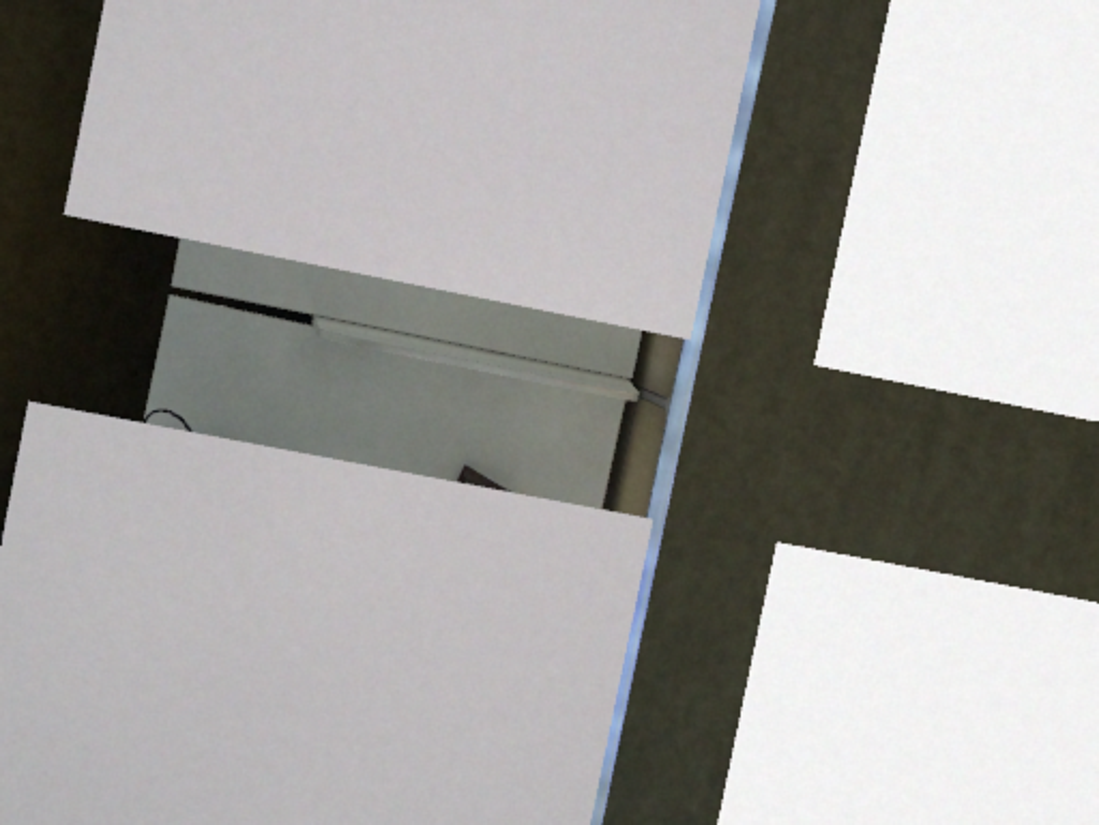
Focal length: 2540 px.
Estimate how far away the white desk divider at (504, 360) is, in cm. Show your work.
Real span ≈ 54.6 cm
Opposite edges: (318, 323), (634, 386)
Span in pixels = √((634 − 318)² + (386 − 323)²) = 322 px
Depth = focal length × real span / span in pixels = 2540 × 54.6 / 322 = 430.7 cm
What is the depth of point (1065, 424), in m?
5.321
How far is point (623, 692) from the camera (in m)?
4.192
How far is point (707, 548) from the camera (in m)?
5.242
